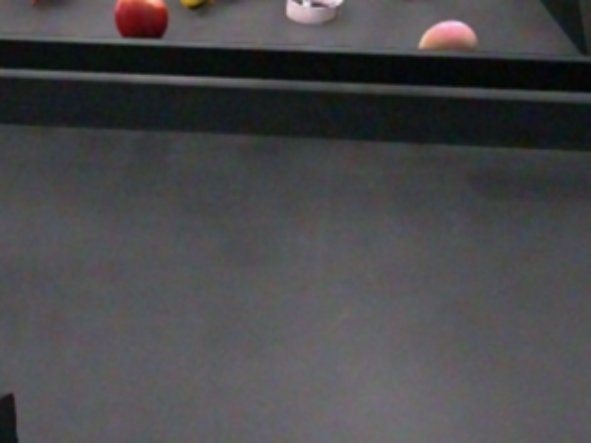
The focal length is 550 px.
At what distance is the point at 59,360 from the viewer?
0.477 m

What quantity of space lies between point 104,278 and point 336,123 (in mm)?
376

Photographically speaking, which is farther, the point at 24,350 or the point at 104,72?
the point at 104,72

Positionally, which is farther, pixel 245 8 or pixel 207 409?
pixel 245 8

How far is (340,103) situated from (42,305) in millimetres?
445

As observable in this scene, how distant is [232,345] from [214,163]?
0.288 m

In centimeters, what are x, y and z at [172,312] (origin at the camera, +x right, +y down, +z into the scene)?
(-12.2, 9.0, 52.7)

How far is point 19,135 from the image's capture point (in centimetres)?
73.4

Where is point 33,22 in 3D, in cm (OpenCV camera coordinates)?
(-44.2, -33.6, 88.3)

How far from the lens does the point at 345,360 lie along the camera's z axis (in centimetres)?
50.4

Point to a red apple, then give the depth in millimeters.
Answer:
(137,6), 777 millimeters

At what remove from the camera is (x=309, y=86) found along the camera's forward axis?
0.727m

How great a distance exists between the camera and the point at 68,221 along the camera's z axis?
61.2 cm

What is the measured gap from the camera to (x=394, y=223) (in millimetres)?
649

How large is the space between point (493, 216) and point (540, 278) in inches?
3.90

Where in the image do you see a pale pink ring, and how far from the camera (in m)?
(314, 8), 0.907 m

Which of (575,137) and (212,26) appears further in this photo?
(212,26)

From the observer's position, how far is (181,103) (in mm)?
731

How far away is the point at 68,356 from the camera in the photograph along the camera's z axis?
48.1cm
